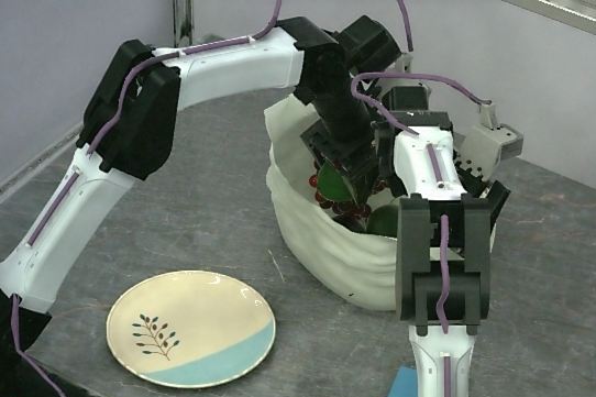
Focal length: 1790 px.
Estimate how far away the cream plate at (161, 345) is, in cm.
220.9
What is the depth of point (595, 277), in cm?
234.9
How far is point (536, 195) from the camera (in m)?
2.473
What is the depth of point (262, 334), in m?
2.224
